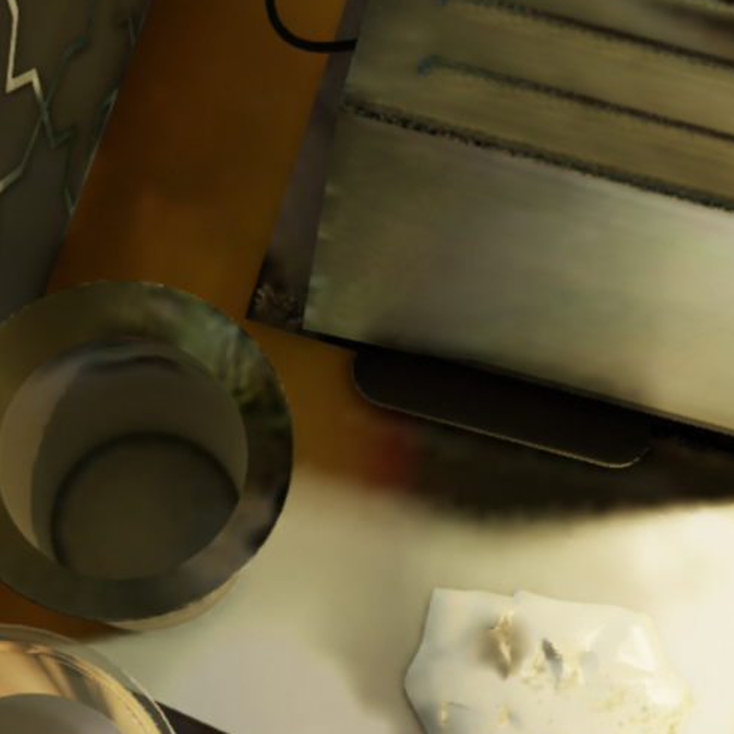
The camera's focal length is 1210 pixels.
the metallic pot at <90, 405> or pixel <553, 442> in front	metallic pot at <90, 405>
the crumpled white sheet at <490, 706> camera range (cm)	60.1
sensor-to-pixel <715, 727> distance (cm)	62.0
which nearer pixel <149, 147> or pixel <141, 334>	pixel <141, 334>
